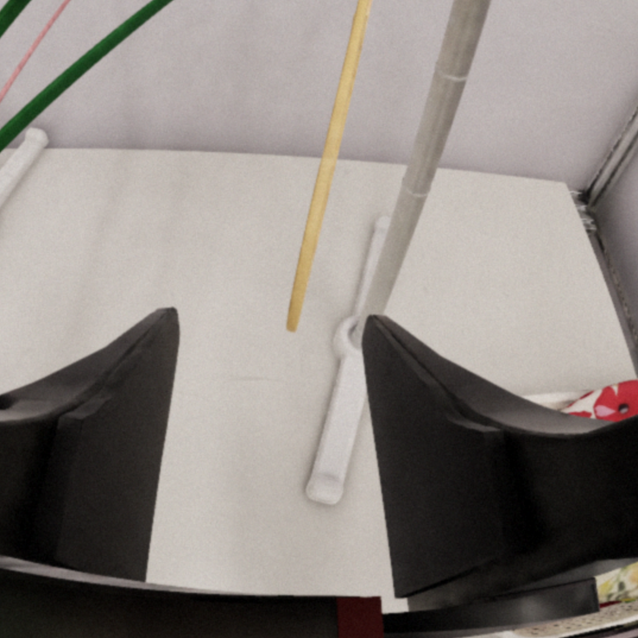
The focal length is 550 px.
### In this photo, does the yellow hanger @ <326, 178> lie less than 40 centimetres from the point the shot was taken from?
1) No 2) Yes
2) Yes

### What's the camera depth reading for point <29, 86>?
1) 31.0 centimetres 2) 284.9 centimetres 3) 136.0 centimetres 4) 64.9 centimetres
4) 64.9 centimetres

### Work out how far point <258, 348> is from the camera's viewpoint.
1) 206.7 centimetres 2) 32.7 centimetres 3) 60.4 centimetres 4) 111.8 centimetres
3) 60.4 centimetres

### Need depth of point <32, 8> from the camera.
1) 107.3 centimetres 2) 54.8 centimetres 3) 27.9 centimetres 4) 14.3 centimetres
2) 54.8 centimetres

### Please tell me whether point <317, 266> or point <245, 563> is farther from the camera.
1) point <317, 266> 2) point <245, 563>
1) point <317, 266>

